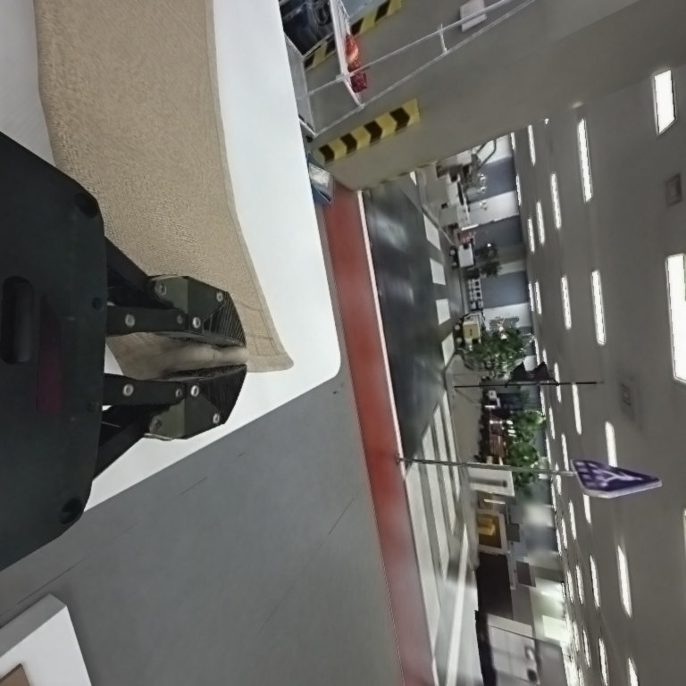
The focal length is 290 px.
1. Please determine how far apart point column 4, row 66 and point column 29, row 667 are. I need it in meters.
1.073
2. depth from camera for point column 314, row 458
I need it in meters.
1.784
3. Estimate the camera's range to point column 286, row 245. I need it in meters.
0.457
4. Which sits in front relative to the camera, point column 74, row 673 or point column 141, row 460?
point column 141, row 460
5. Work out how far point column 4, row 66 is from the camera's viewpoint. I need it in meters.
0.199
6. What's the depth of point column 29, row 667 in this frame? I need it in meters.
0.619
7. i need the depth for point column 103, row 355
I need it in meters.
0.071
